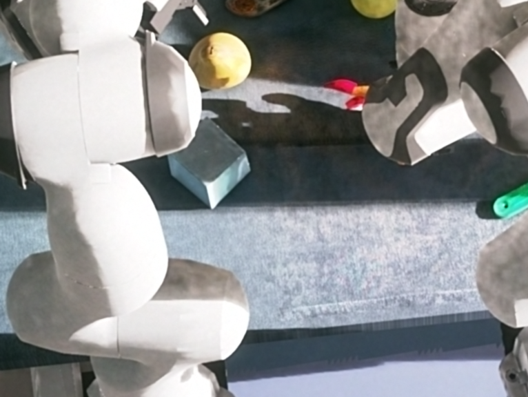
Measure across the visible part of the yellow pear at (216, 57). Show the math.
True size ≈ 6.9 cm
Opposite edges: (206, 36), (231, 86)
Size in the image = √((231 - 206)² + (86 - 36)²) = 56 px
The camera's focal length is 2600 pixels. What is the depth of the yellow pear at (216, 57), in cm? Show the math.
Distance from the camera = focal length × true size / size in the image = 2600 × 6.9 / 56 = 320.4 cm
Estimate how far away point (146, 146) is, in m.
2.484
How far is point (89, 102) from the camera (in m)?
2.459
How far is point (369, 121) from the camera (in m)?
2.861
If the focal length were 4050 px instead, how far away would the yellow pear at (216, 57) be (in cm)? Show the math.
Distance from the camera = focal length × true size / size in the image = 4050 × 6.9 / 56 = 499.0 cm
